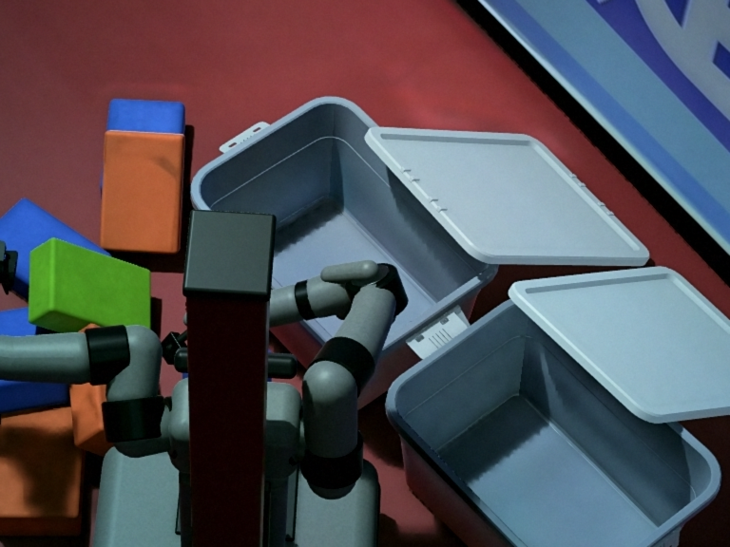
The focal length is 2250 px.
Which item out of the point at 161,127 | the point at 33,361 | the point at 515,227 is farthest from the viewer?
the point at 161,127

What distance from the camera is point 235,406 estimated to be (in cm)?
302.2

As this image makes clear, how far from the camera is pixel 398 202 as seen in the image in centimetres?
420.7

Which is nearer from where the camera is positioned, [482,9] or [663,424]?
[663,424]

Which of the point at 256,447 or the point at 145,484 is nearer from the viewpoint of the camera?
the point at 256,447

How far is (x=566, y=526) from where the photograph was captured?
401.9 centimetres

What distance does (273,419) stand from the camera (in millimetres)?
3391

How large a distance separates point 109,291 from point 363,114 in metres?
0.573

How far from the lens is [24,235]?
167.08 inches

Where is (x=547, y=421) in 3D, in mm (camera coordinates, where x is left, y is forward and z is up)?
(-336, 4137, -272)

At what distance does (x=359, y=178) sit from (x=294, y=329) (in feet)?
1.212

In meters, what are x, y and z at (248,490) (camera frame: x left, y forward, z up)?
(0.166, 3.207, -0.309)

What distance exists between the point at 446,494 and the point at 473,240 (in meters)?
0.446

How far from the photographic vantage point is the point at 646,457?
12.929 feet

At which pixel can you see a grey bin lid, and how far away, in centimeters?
(518, 190), 426.4 centimeters

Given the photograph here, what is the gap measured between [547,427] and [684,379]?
11.65 inches

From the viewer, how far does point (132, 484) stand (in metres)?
3.804

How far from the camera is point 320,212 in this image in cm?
438.4
